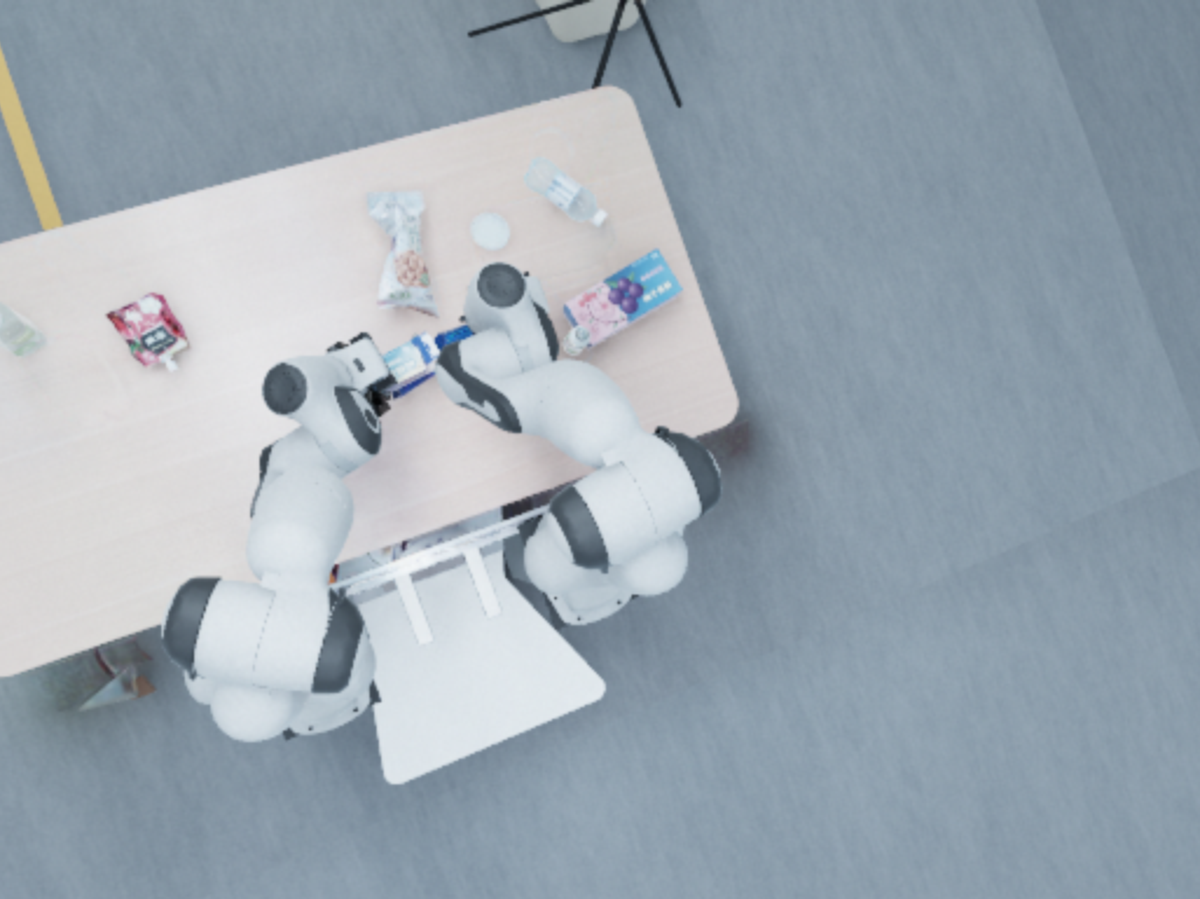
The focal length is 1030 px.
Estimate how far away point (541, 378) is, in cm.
131.2
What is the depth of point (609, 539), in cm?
119.7
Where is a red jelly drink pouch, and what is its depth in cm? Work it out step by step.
Position in the image: (143, 324)
Edges: (132, 302), (170, 361)
Span in the image = sqrt((170 - 132)^2 + (361 - 302)^2) = 70 px
Physical span: about 11.4 cm
Distance = focal length * physical span / span in the image = 1030 * 11.4 / 70 = 167.7 cm
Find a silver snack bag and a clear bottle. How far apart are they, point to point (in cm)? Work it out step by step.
Silver snack bag: pixel (391, 207), depth: about 185.1 cm
Clear bottle: pixel (550, 181), depth: about 188.4 cm
Offset in the image plane: about 29.0 cm
Depth offset = 188.4 - 185.1 = 3.3 cm
Distance = sqrt(offset in the image plane^2 + depth offset^2) = sqrt(29.0^2 + 3.3^2) = 29.2 cm
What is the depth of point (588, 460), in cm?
123.4
